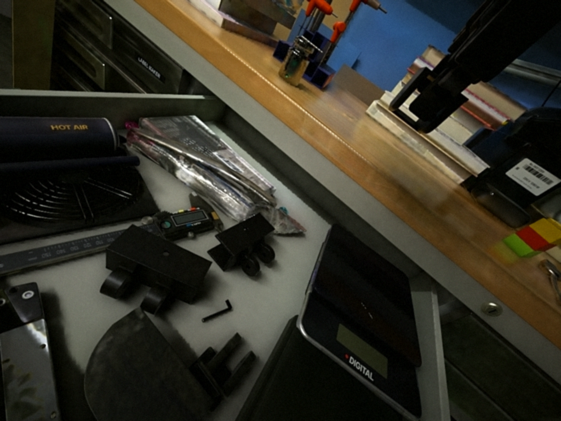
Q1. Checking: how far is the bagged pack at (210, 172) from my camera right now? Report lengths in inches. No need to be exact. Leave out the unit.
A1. 12

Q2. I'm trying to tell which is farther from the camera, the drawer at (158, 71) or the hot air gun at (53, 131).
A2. drawer

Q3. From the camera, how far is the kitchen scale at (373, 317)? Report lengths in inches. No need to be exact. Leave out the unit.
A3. 10

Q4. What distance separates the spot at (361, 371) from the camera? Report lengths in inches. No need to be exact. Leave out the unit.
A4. 9

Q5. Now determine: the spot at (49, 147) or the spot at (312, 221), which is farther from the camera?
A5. spot at (312, 221)

